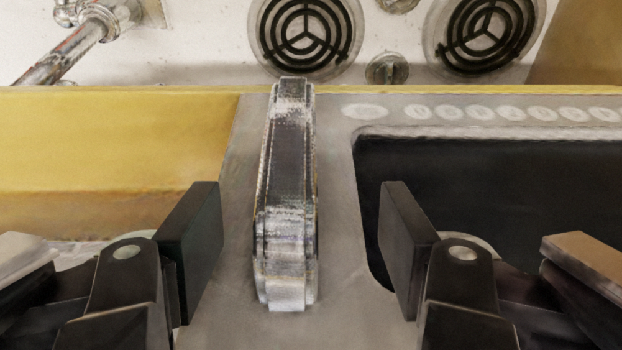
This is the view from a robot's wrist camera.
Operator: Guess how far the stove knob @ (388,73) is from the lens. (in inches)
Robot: Around 17.7 inches
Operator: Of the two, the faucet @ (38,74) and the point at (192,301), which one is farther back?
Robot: The faucet @ (38,74)
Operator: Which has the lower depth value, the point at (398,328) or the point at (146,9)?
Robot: The point at (398,328)
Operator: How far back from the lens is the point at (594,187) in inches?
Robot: Around 6.7 inches
